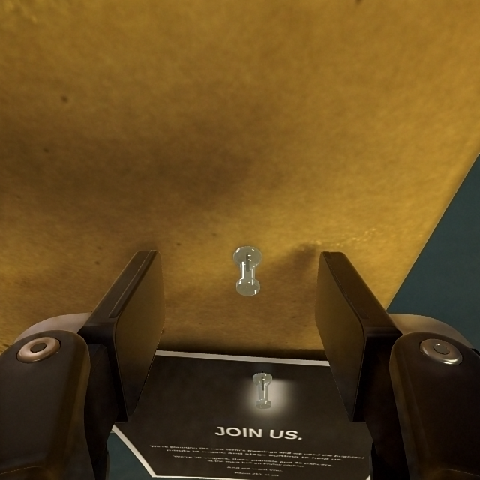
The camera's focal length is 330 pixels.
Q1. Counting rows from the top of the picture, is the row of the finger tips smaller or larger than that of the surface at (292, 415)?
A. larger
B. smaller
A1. B

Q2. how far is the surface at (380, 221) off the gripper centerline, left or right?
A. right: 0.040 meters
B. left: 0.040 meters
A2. A

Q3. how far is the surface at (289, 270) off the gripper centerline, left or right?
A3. Right: 0.016 meters.

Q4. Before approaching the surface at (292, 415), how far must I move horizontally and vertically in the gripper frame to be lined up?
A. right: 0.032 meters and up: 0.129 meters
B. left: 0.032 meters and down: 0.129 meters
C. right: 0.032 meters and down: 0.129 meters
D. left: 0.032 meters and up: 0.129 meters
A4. C

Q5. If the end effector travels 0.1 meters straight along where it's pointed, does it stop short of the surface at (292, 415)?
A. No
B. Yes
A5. A

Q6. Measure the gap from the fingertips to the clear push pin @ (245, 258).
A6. 0.008 meters.

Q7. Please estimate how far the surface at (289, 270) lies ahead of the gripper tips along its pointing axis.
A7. 0.015 meters.

